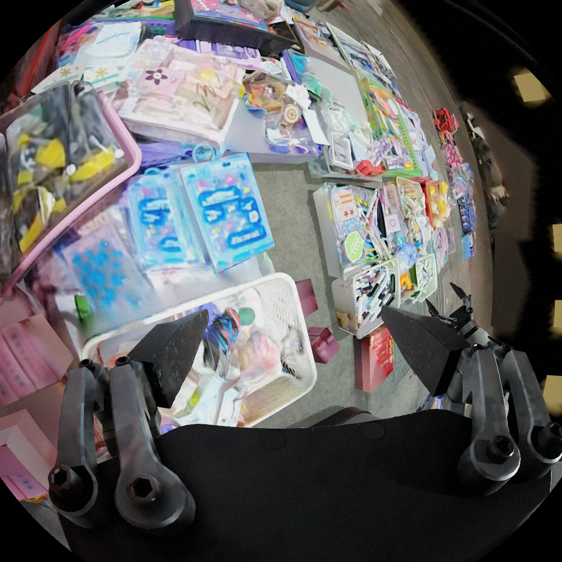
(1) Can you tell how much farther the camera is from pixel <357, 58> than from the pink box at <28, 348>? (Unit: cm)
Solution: 59.8
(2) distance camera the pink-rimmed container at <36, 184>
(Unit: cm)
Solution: 13.2
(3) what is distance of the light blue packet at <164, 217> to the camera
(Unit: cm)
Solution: 26.6
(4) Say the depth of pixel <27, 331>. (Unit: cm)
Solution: 11.3
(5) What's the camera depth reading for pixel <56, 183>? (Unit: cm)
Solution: 15.1
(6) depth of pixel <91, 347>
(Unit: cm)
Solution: 16.9
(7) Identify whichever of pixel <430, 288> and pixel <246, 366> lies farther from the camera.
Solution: pixel <430, 288>
